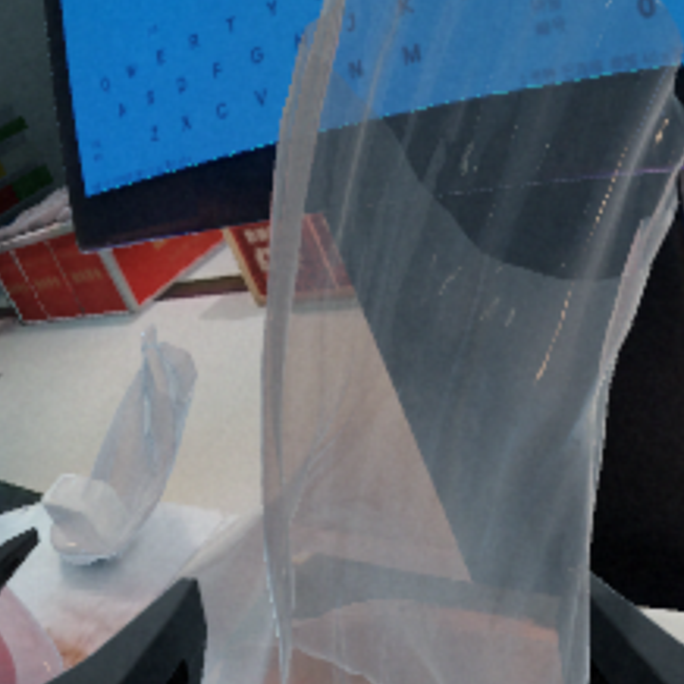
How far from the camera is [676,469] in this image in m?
0.319

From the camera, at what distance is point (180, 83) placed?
281mm

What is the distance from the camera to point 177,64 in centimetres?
27.9

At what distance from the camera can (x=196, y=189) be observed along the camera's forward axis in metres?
0.290

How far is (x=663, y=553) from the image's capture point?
0.356m

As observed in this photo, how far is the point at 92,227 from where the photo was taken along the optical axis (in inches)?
13.55

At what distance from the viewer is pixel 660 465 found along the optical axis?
32.4 centimetres

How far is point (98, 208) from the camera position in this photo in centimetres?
33.7

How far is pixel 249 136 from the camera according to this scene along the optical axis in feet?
0.868
